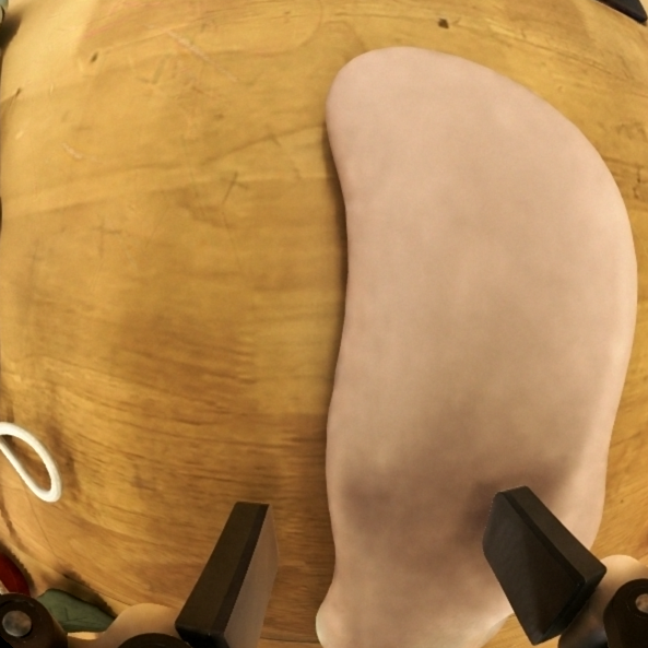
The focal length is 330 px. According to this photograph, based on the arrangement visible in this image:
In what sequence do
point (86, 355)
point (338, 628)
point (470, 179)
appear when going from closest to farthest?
point (470, 179) → point (338, 628) → point (86, 355)

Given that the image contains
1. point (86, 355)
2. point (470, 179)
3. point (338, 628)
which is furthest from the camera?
point (86, 355)

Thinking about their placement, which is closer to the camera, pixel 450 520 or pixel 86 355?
pixel 450 520

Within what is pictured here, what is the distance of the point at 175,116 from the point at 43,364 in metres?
0.120

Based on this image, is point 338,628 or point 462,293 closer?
point 462,293

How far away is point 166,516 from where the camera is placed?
0.117 meters

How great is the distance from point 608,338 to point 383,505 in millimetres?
74

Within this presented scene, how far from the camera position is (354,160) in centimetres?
7.4

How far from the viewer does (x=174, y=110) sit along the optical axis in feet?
0.318

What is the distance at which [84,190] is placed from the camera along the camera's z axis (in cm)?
10.2

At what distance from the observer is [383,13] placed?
0.089 m

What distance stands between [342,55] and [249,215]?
7.0 centimetres

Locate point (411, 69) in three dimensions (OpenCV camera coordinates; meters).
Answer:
(0.021, -0.062, 0.063)

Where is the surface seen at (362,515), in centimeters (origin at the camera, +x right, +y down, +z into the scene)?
(1.0, 5.1, 7.8)

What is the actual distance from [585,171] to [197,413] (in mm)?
142

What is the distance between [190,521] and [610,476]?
196 millimetres

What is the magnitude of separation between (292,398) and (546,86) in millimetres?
159

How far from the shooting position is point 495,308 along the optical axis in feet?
0.222

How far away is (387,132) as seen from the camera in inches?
2.62

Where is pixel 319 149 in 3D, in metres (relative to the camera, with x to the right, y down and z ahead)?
(-0.002, -0.057, 0.098)

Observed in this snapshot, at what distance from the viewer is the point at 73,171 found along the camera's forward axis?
0.331 feet

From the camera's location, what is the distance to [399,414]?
0.072 m

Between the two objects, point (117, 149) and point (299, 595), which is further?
point (299, 595)
